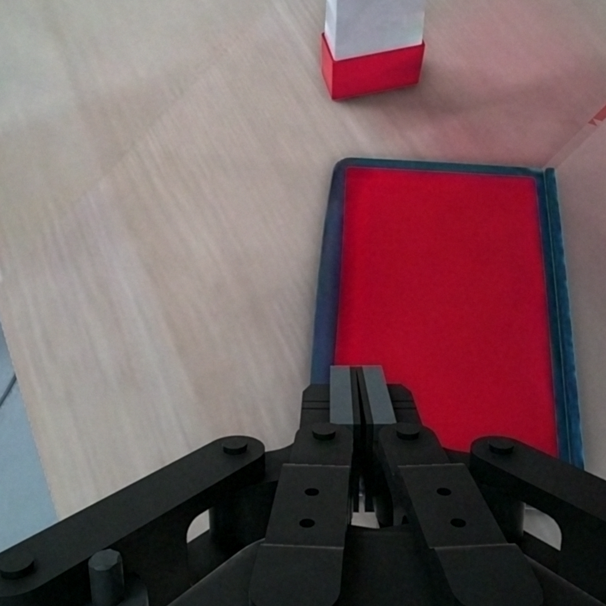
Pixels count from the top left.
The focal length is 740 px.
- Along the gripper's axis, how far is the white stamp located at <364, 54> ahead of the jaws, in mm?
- 125 mm.
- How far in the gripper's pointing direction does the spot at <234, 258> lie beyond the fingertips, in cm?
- 8 cm.
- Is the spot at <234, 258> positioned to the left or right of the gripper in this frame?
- Left.
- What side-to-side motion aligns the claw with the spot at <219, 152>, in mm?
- 48 mm to the left.
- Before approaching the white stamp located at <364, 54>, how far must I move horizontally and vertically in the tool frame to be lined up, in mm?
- 8 mm to the right, then 92 mm up.
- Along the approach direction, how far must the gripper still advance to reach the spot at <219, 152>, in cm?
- 12 cm.
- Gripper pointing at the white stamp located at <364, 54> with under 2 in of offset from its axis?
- No.
